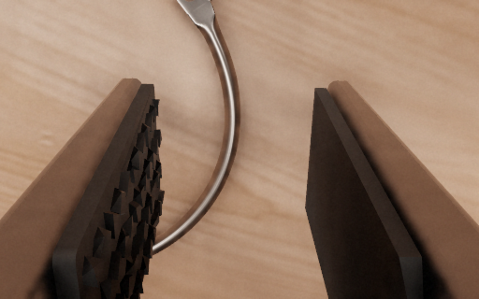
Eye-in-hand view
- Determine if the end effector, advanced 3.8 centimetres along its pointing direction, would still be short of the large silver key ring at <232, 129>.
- no
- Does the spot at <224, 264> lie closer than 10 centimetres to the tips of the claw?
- yes
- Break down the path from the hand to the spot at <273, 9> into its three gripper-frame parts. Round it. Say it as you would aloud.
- right: one centimetre, up: two centimetres, forward: two centimetres
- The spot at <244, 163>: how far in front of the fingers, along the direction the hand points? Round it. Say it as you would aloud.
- two centimetres
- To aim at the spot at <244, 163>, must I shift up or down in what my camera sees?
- down
